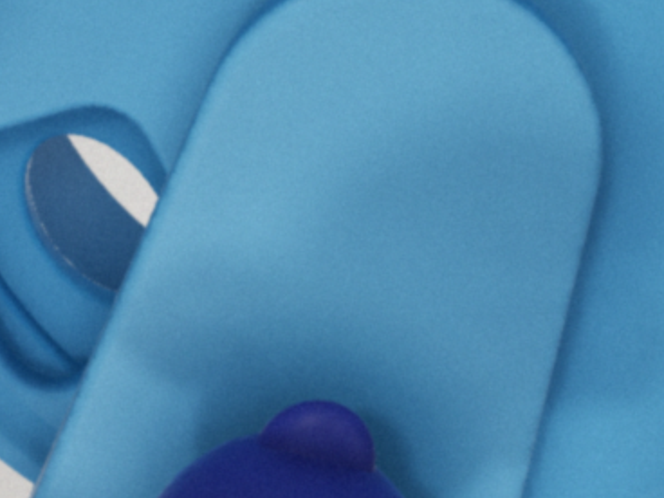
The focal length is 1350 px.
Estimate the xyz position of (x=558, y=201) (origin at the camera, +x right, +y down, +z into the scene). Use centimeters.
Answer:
(1.4, -0.3, 8.3)

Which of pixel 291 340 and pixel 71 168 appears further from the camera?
pixel 71 168

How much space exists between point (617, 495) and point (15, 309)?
0.151 ft

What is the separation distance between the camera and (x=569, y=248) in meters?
0.084

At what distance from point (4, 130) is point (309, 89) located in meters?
0.023

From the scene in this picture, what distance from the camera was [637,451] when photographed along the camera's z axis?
0.097m

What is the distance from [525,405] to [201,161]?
0.028m

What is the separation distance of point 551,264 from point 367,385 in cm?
1.5

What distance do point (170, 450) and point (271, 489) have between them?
0.016 m

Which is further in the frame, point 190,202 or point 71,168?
point 71,168

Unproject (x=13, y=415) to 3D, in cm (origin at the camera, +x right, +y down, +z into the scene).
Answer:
(-2.3, 1.2, 9.8)

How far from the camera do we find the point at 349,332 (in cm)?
8.8

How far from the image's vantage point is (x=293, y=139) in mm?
81

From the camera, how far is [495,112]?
8.0 centimetres

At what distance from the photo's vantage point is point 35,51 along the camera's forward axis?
0.083 m

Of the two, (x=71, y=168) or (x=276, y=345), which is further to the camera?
(x=71, y=168)

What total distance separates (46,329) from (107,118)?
0.018 m

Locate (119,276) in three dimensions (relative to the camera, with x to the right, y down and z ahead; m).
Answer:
(-0.017, 0.002, 0.111)

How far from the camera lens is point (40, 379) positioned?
98 mm

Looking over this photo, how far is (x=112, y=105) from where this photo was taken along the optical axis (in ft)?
0.279

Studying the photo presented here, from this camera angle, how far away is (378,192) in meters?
0.083
